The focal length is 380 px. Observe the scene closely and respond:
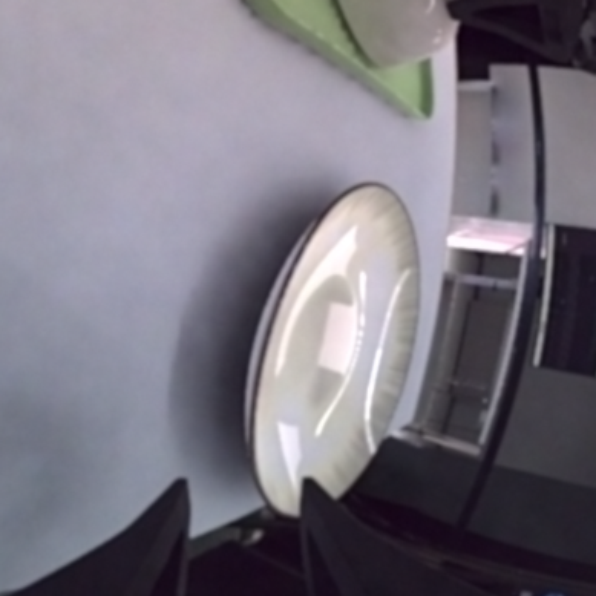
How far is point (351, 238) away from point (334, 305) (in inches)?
1.52

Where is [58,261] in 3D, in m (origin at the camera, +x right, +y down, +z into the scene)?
(-0.067, -0.010, 0.091)

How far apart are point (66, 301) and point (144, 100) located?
0.07m

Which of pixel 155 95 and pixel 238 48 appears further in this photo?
pixel 238 48

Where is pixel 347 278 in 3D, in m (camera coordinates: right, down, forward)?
(0.029, -0.011, 0.220)

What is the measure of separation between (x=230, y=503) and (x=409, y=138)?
1.006 ft

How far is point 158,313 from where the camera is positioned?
124 millimetres

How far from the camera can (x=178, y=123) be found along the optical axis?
11.6cm

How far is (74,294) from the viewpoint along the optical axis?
0.10m

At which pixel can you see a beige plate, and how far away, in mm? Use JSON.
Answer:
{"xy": [362, 255], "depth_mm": 224}

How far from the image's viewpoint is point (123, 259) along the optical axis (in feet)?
0.36

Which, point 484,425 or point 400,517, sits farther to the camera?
point 400,517

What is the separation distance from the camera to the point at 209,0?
11.3 centimetres

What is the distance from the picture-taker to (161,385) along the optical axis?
131 millimetres

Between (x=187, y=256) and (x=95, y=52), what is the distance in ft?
0.25

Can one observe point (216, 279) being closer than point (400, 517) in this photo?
Yes

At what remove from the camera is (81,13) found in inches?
3.00

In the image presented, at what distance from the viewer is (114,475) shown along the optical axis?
0.385ft
